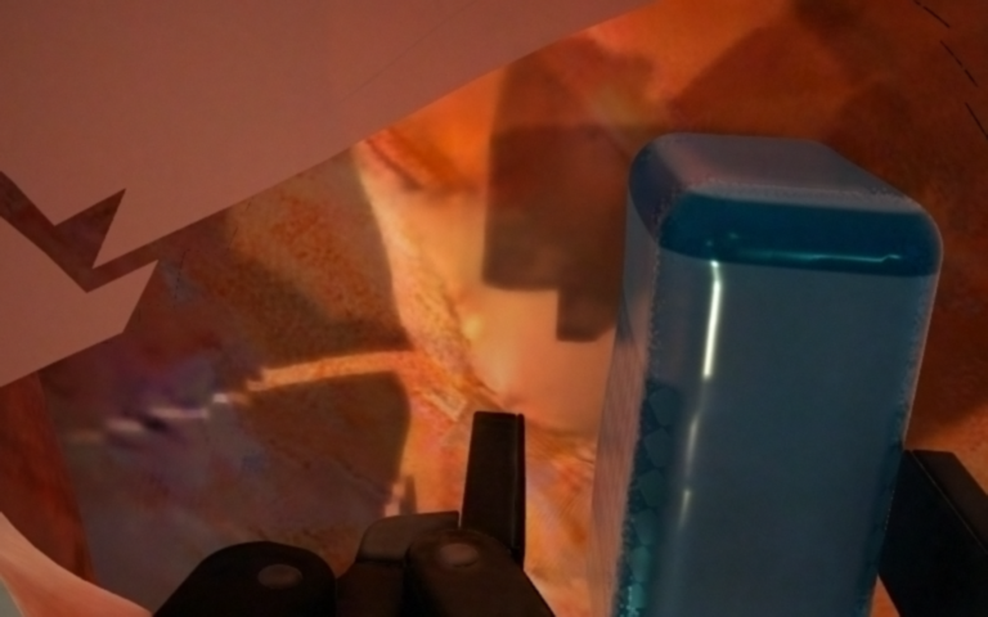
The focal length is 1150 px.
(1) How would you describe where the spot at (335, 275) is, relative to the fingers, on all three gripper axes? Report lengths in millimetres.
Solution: Left 61 millimetres; up 17 millimetres; forward 46 millimetres
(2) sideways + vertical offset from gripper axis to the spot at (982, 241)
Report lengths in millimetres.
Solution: Right 54 millimetres; up 25 millimetres
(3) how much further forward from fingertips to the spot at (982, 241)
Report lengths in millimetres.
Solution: Approx. 44 millimetres
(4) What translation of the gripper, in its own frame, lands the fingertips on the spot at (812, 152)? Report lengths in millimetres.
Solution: Right 18 millimetres; up 45 millimetres; forward 22 millimetres
